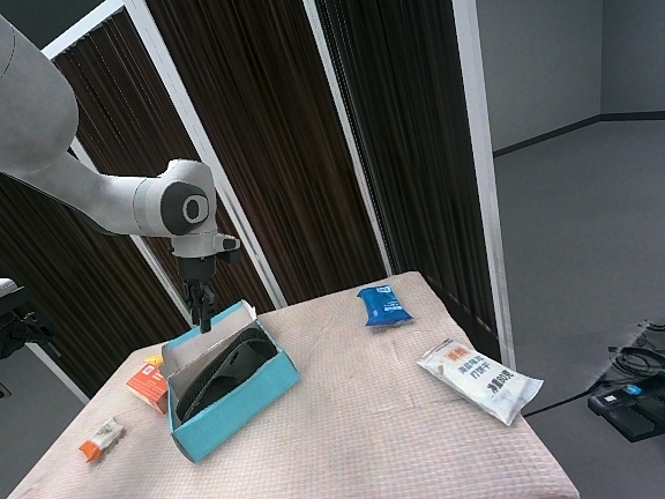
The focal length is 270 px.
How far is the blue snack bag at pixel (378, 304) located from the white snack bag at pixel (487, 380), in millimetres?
Approx. 304 mm.
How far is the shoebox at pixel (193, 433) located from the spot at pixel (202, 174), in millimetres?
Approx. 514 mm.
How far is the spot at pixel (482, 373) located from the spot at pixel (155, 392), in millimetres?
Approx. 794 mm.
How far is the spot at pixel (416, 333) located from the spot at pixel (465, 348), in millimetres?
Approx. 117 mm.
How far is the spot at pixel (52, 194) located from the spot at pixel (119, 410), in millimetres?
Approx. 760 mm.
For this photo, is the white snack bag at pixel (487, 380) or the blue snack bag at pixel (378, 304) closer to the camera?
The white snack bag.
